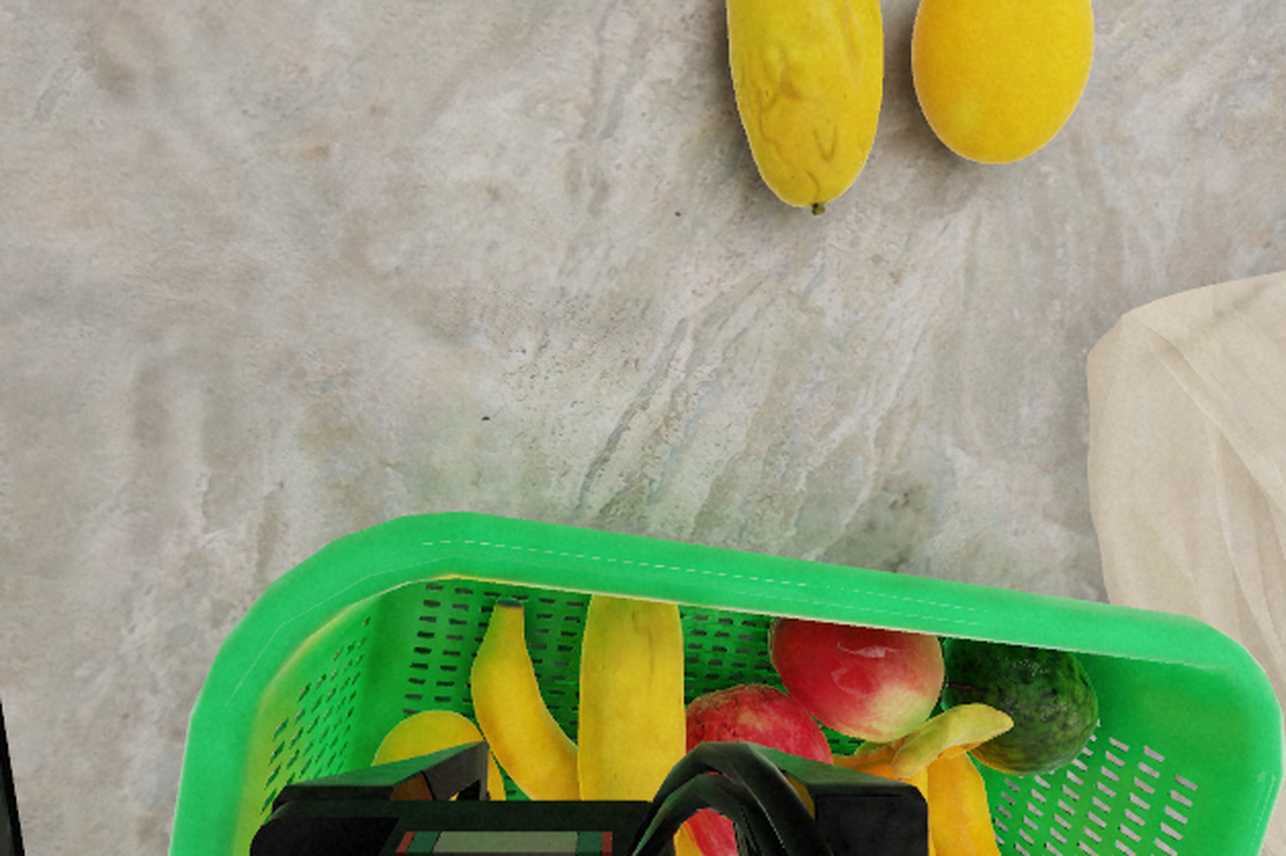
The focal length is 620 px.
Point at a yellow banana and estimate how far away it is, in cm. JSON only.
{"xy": [545, 762], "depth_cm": 24.2}
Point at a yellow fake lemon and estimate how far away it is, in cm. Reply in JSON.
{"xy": [1033, 29], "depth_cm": 22.1}
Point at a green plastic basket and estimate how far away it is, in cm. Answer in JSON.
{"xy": [312, 613], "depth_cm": 15.1}
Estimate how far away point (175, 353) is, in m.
0.228
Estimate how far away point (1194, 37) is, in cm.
30.3
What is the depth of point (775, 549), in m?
0.291
